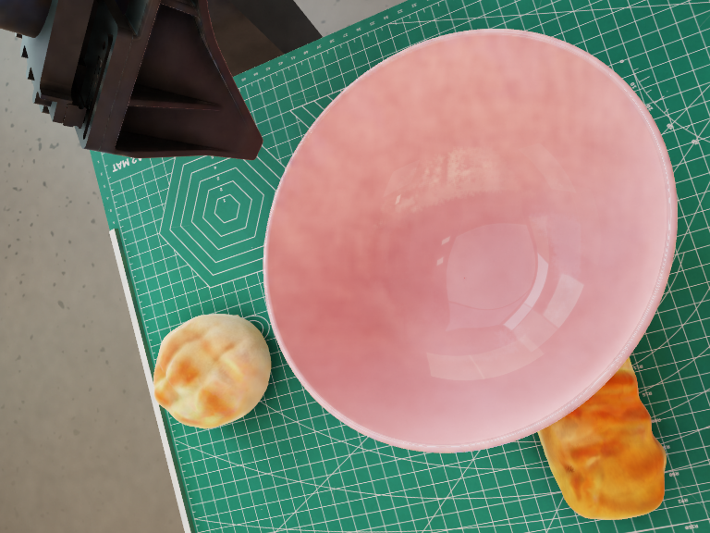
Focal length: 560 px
Between the light brown bread at 218,359 and pixel 79,269, the one that lies farther from the camera is pixel 79,269.
Between pixel 52,391 and the pink bowl at 410,256, the one that lies farther from the camera is pixel 52,391.
Between pixel 228,348 and pixel 201,26, the one that lies farther from the camera is pixel 228,348.
Between pixel 273,384 and pixel 618,309, the one that lies farther from the camera is pixel 273,384.
Pixel 258,252 appears at a camera distance of 0.402 metres.
The real-world distance between the light brown bread at 218,359 and pixel 201,26 is approximately 0.214 metres.
